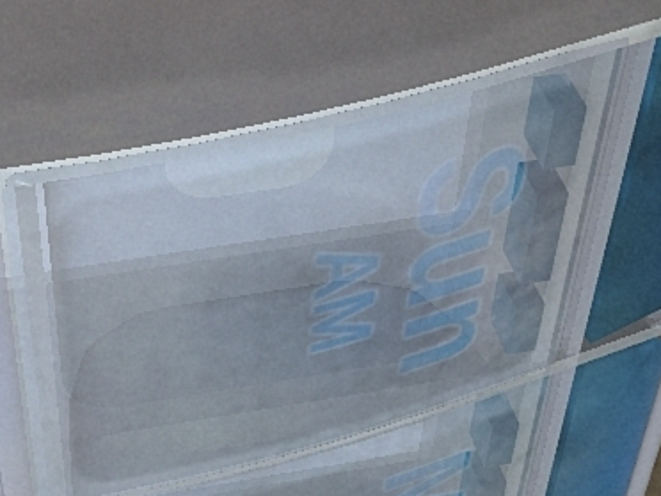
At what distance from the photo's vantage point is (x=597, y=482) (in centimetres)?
14.2

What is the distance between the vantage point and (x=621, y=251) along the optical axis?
120 mm

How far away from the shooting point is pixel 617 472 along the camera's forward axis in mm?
142

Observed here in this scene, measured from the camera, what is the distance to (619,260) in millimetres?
120

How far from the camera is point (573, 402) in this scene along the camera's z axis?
13.1cm

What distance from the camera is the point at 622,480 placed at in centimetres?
14.4
